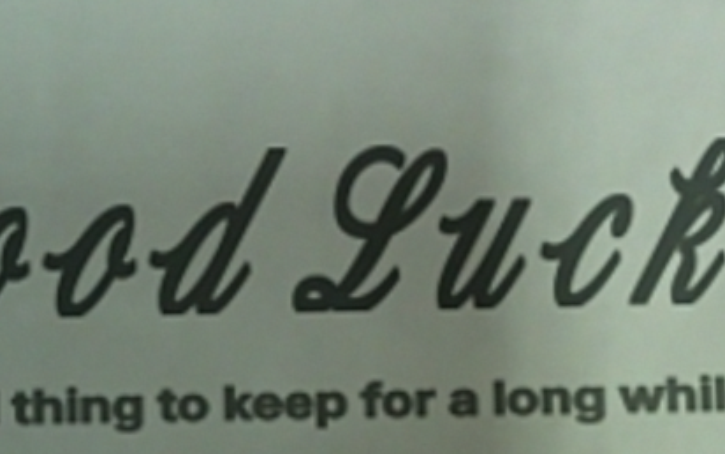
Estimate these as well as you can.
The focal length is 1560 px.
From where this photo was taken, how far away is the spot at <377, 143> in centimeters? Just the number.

7.3

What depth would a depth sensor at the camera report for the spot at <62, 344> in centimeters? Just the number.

7.1

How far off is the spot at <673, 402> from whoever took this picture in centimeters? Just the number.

7.2

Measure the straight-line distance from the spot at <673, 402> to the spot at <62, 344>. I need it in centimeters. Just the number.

2.8

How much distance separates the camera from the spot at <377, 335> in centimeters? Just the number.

7.2

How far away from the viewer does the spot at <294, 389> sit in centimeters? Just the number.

7.1

